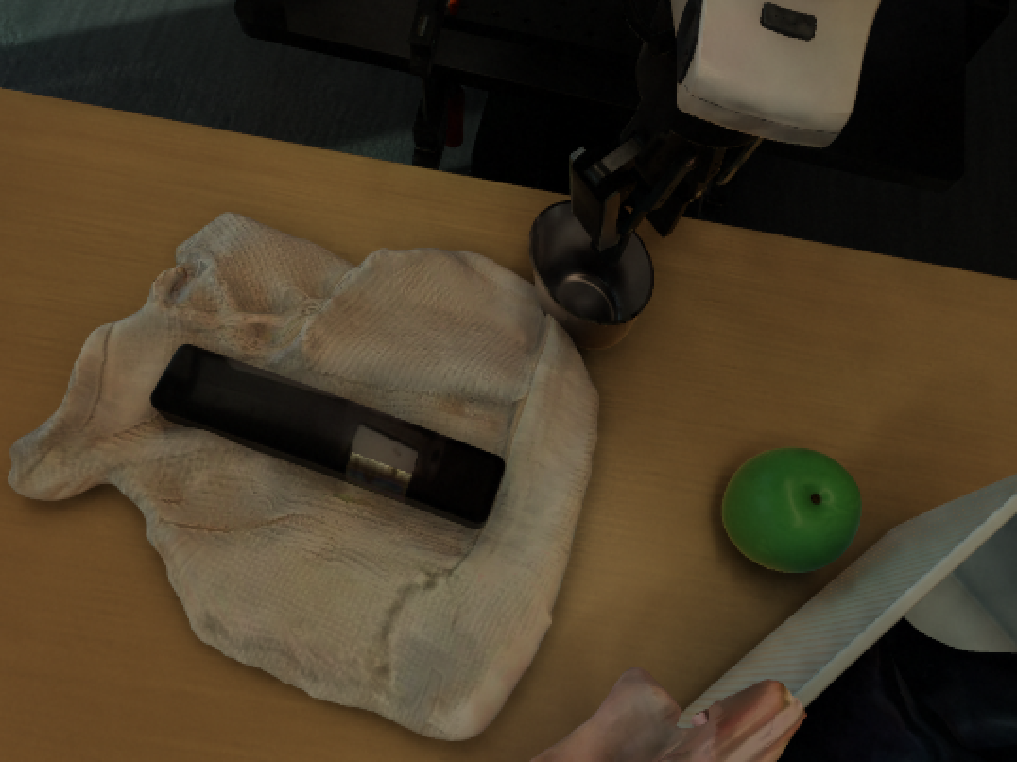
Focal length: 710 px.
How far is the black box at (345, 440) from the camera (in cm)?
41.5
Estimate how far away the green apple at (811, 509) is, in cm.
40.4
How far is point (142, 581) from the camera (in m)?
0.43
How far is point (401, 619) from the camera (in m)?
0.41
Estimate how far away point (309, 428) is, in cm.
41.7
